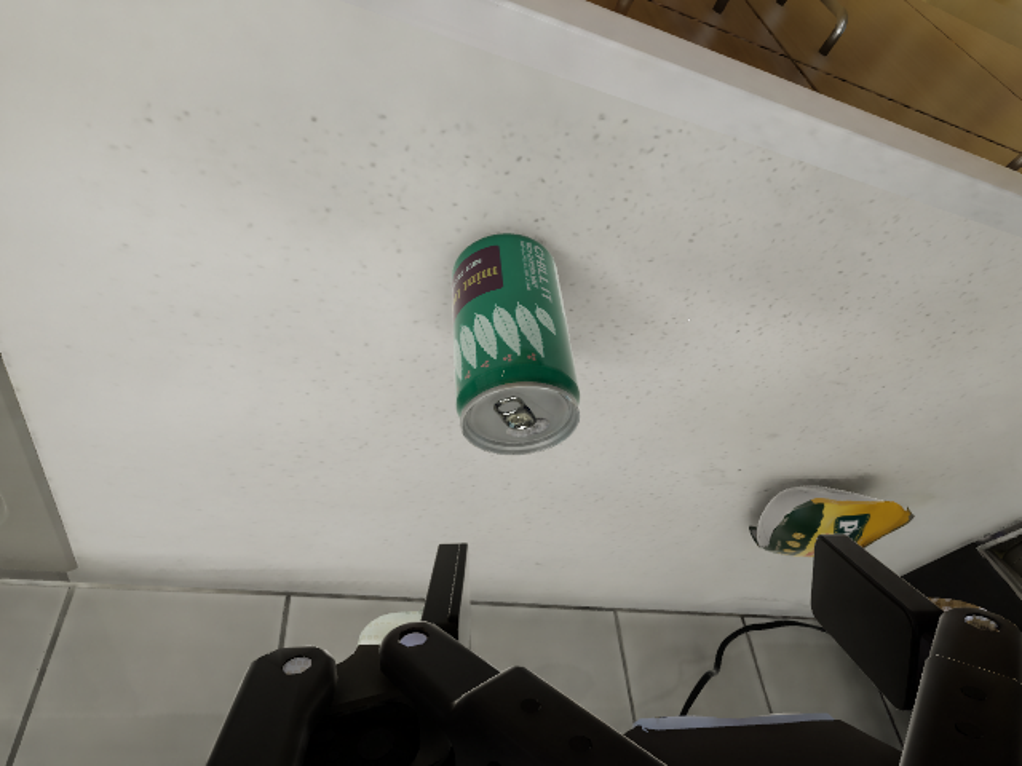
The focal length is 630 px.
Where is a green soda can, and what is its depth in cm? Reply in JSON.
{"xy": [492, 371], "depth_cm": 26.7}
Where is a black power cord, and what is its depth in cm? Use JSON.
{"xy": [692, 694], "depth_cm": 68.5}
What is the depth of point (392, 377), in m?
0.41
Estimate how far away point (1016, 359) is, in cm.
45.4
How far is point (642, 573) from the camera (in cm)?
72.5
